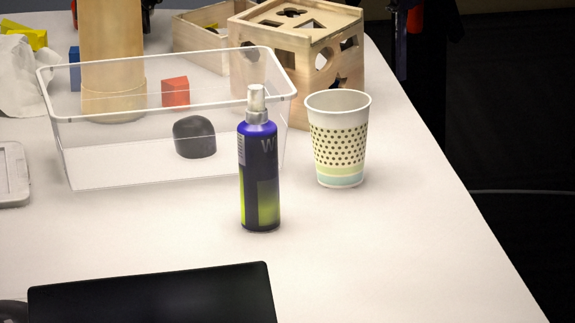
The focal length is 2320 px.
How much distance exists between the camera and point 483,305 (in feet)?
9.01

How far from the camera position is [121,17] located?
127.45 inches

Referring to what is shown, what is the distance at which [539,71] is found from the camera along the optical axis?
5.38 m

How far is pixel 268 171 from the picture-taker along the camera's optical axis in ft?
9.57

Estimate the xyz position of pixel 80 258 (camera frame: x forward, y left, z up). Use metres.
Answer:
(2.891, 0.258, -0.121)

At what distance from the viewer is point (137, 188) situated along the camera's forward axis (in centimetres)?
308.7

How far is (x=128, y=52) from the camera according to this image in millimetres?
3262

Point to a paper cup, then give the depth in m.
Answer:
(335, 162), 3.050 m

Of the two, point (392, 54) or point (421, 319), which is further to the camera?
point (392, 54)

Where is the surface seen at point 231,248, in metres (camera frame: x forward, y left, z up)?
(2.907, 0.070, -0.109)

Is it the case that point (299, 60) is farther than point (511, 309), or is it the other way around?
point (299, 60)

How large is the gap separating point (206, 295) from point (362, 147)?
0.69 meters

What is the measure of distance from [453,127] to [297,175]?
2.00 metres

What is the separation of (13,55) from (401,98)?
570 millimetres

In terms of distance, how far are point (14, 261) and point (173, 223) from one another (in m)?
0.22

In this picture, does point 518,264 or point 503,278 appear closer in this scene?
point 503,278

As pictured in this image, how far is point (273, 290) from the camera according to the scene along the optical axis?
9.176ft

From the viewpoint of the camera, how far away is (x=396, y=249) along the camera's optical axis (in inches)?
113.97

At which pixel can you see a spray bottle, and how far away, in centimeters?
(262, 215), 293.7 centimeters
